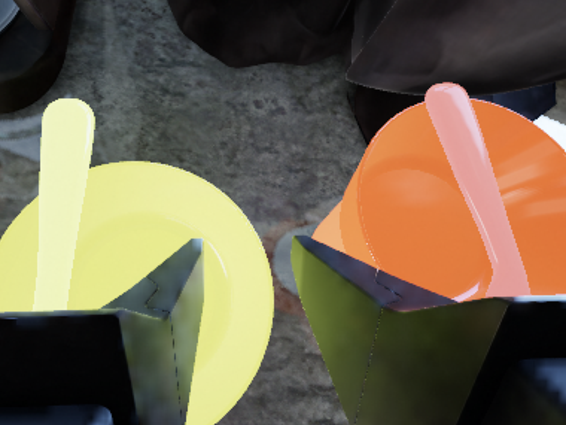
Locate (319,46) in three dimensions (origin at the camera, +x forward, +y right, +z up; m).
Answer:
(0.330, 0.025, 0.154)

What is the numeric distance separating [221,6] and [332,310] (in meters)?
0.331

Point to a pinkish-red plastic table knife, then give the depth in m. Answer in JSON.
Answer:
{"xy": [483, 200], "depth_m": 0.171}

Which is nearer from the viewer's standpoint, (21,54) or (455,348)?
(455,348)

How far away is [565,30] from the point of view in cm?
27.1

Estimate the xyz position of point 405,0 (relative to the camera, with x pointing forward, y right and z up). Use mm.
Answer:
(260, 77, 146)

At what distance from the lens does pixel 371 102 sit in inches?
13.42

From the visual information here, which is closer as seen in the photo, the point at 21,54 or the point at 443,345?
the point at 443,345

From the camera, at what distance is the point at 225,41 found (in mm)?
307

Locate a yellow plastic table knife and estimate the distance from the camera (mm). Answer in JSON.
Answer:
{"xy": [58, 140], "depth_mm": 122}

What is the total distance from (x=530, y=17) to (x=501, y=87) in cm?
6.5

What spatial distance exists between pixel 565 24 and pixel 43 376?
0.340 metres

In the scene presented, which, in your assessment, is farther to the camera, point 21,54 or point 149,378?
point 21,54

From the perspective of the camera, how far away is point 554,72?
1.000ft

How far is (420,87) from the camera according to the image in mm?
315

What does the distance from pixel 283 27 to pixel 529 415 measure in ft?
1.133

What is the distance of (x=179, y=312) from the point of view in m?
0.065

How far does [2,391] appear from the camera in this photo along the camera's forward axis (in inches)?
1.33

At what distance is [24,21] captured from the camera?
0.243m
